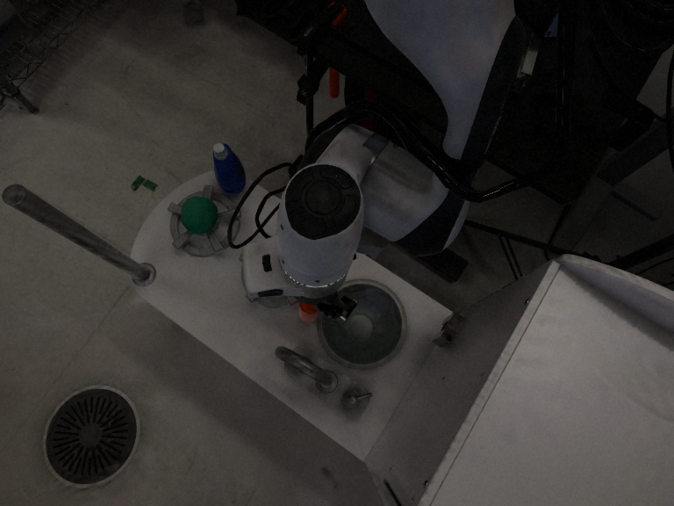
**Question:** What is the distance between the camera and the point at (551, 384) in cm? No need to be exact.
**Answer:** Maybe 40 cm.

**Question:** What's the length of the vector from the faucet spout @ (304, 364) to the flat panel @ (597, 272) in cm? No need to be exact.
**Answer:** Roughly 38 cm.

**Question:** depth of the point at (118, 463) relative to the faucet spout @ (304, 364), how much more
(Unit: cm) No need to be exact.
**Answer:** The point at (118, 463) is farther by 51 cm.

